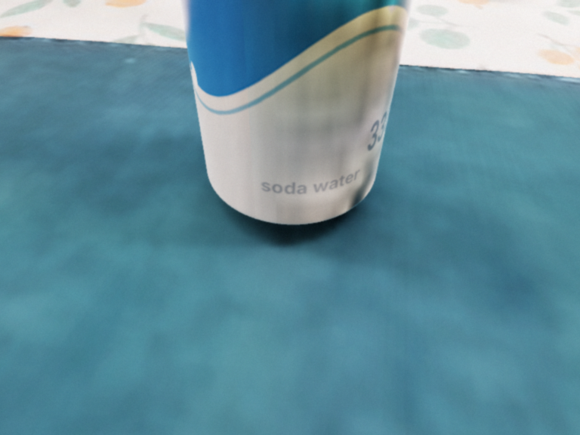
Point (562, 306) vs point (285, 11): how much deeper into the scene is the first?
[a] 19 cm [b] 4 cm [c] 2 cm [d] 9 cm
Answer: [b] 4 cm
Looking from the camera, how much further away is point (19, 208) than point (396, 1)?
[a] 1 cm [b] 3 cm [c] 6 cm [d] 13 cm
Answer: [c] 6 cm
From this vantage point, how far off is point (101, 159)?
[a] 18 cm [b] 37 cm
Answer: [a] 18 cm
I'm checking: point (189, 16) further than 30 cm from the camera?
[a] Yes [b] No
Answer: [b] No
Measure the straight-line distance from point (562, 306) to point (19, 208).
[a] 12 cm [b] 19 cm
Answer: [b] 19 cm
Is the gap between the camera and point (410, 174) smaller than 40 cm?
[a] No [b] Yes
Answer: [b] Yes
